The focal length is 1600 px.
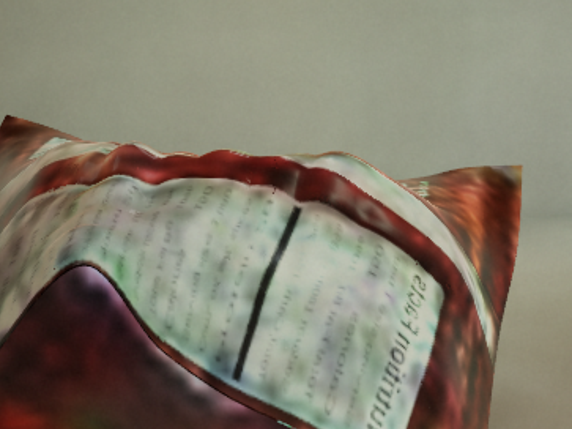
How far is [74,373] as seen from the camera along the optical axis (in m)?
0.290

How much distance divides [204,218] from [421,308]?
44 mm

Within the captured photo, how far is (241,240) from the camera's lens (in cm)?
29.0

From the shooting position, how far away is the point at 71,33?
47.8cm

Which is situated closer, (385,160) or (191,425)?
(191,425)

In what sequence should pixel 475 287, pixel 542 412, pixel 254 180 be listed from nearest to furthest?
pixel 254 180
pixel 475 287
pixel 542 412

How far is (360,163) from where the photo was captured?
0.313 meters

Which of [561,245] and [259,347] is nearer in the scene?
[259,347]

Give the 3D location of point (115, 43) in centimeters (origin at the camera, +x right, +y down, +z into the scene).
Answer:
(-5.2, -5.2, 48.5)

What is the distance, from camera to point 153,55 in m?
0.491

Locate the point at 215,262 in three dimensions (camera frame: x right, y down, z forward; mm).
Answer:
(-13, 9, 286)

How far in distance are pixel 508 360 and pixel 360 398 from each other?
13.3cm

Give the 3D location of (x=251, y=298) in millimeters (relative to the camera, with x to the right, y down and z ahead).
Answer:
(-6, 15, 282)

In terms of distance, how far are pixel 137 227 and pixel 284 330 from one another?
0.107 ft

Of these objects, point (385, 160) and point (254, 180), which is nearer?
point (254, 180)

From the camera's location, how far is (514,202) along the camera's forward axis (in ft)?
1.199

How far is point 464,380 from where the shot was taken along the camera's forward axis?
0.303 metres

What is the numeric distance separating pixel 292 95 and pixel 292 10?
0.089 feet

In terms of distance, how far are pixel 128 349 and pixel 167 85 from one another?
0.222 metres

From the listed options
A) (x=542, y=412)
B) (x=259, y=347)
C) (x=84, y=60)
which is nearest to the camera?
(x=259, y=347)

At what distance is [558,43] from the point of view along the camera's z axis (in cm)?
56.0

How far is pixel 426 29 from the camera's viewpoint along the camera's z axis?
53.4 centimetres

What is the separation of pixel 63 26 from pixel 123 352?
0.695 feet
